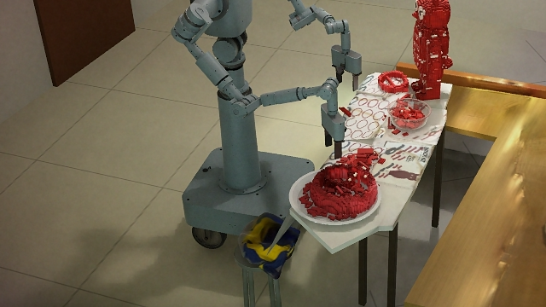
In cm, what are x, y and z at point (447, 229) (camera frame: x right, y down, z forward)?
(74.8, 32.7, 370.7)

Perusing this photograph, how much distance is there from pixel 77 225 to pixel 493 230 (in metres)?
2.18

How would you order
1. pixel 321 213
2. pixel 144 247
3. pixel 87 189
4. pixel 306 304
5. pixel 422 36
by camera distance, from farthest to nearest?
pixel 87 189
pixel 144 247
pixel 306 304
pixel 422 36
pixel 321 213

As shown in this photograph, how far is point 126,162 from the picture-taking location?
505.7 centimetres

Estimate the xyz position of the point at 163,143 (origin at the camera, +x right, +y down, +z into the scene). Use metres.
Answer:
(-0.659, -0.059, 5.198)

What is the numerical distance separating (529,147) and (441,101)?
0.56 meters

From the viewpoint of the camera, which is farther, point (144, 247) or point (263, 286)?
point (144, 247)

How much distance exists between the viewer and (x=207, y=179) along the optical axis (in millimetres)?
4273

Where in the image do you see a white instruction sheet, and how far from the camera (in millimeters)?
(407, 170), 3522 millimeters

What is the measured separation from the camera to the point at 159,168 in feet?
16.37

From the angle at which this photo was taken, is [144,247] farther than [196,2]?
Yes

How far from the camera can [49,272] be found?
4.31m

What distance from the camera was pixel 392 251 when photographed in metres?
3.72

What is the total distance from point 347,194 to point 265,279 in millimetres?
989

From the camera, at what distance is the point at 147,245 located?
4.44 meters

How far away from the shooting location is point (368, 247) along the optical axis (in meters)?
4.33

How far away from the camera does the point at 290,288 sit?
412.1 centimetres

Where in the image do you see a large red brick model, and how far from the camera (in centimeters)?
(435, 43), 373.7 centimeters

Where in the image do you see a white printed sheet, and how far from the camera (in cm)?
[437, 117], 383.1 cm

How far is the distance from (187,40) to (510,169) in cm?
166.5

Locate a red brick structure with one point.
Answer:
(326,176)
